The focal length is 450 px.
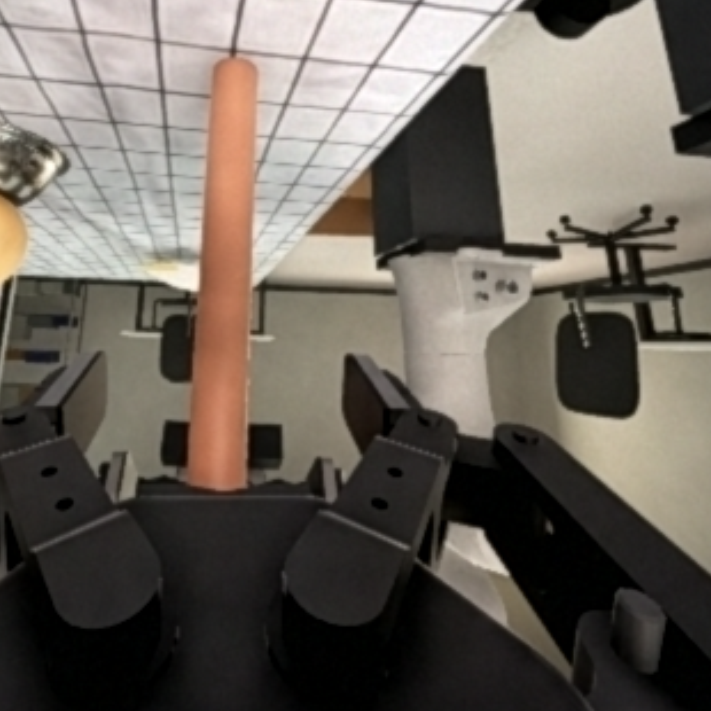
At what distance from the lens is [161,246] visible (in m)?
0.640

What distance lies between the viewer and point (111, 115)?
0.779 ft

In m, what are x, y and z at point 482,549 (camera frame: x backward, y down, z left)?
(-0.642, 0.182, -0.106)

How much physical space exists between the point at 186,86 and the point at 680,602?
26.8 cm

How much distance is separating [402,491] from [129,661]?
44 millimetres

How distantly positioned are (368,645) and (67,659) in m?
0.032

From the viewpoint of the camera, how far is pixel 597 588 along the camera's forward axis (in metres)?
0.093

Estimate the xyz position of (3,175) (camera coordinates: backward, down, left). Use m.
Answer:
(-0.251, -0.130, 0.263)

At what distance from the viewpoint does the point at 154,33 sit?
167mm

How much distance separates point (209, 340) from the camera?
199 mm

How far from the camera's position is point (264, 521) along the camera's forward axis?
81mm

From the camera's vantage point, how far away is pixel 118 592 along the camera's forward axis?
5.5cm

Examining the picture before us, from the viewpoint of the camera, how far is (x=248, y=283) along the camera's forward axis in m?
0.208
